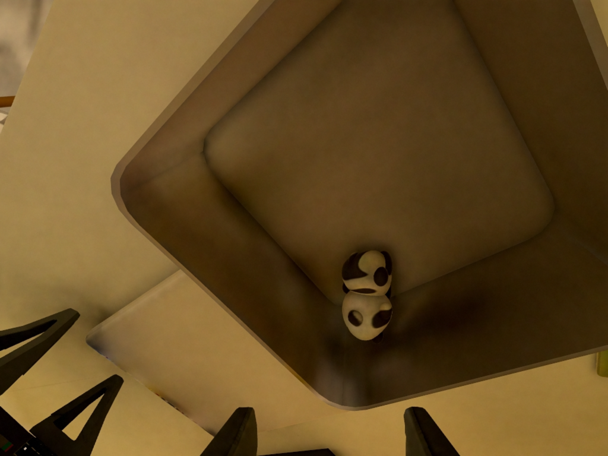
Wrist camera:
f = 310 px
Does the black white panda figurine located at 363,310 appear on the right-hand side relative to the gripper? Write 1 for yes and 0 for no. 1
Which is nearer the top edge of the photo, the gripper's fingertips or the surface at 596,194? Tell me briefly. The surface at 596,194 is closer to the top edge than the gripper's fingertips.
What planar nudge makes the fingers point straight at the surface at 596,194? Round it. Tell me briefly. The offset is 4 in right and 2 in up.
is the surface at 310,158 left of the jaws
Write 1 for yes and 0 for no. 1
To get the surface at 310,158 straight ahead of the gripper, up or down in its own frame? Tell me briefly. You'd move up.
